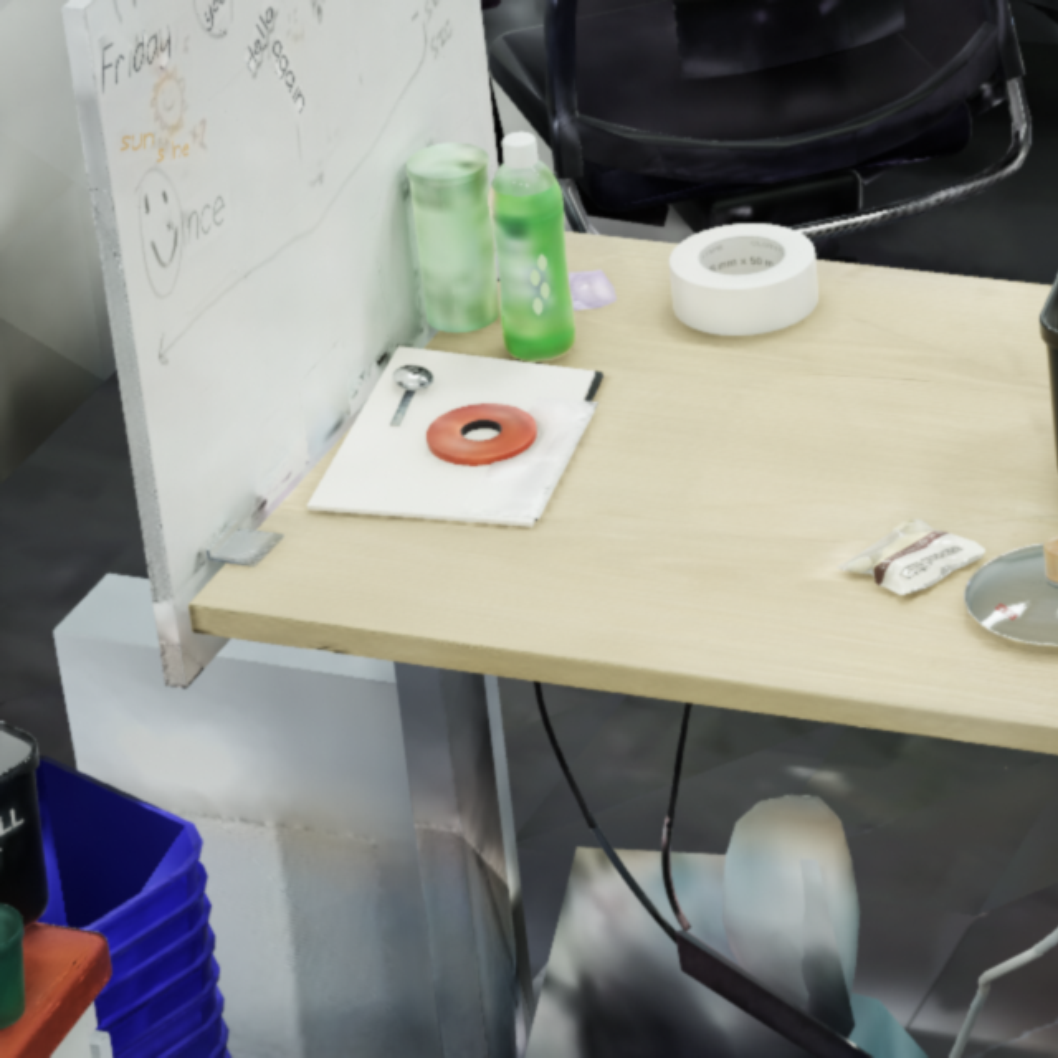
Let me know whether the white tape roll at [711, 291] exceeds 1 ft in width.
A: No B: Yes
A: No
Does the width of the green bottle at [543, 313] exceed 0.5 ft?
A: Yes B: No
B: No
